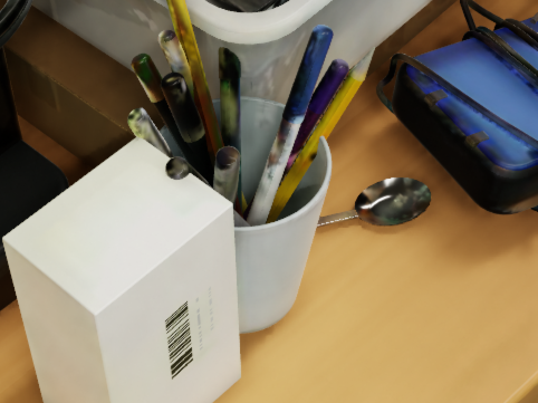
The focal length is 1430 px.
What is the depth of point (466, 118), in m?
0.669
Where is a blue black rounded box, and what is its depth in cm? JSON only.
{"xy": [460, 87], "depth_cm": 68.5}
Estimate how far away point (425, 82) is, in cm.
68.7
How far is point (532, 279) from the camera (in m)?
0.674
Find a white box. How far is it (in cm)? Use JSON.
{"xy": [95, 282], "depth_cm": 53.0}
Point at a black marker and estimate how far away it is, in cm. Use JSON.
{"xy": [175, 89], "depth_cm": 59.0}
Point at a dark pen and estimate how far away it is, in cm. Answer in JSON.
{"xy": [231, 65], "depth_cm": 61.1}
